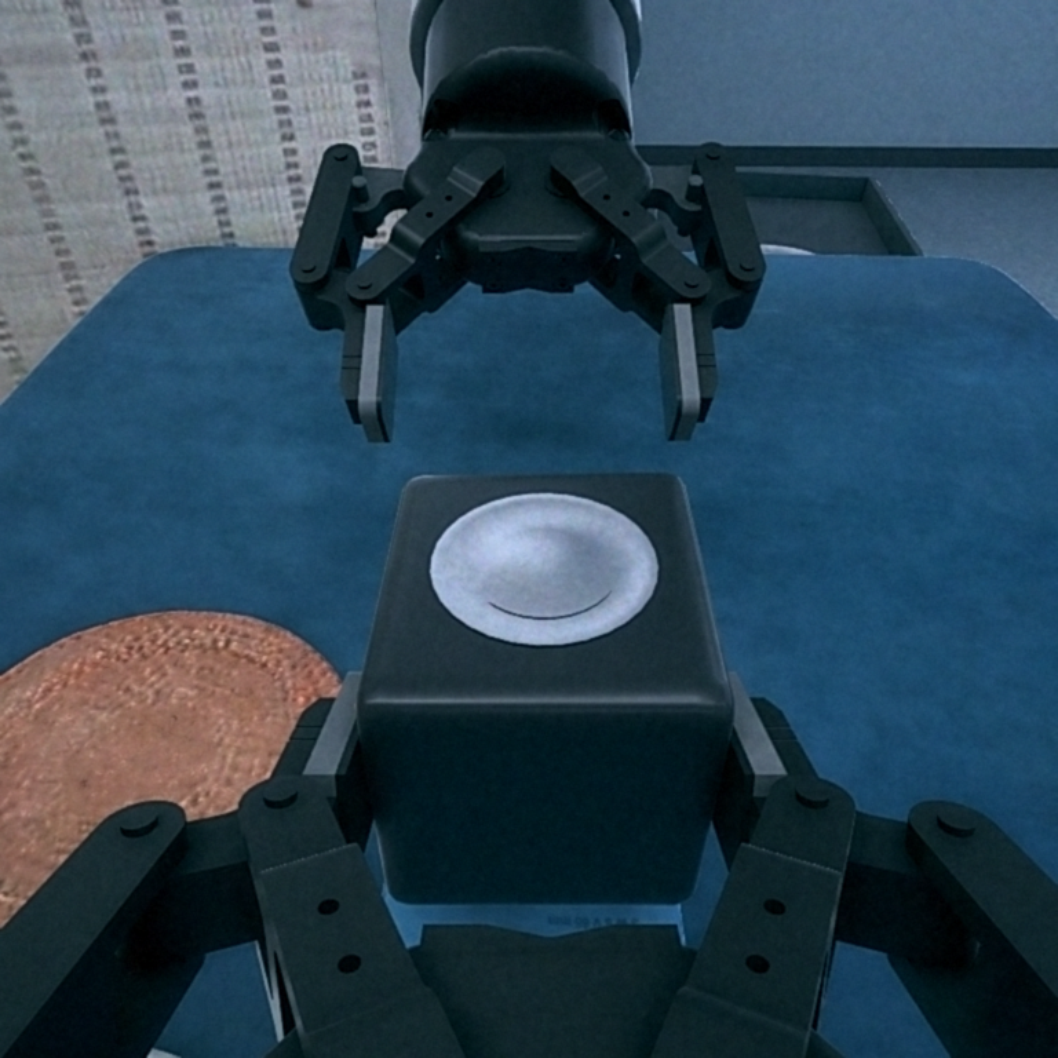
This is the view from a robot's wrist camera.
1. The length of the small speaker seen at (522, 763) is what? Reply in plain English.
Around 8.5 cm long.
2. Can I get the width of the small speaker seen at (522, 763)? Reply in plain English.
Around 6.0 cm across.
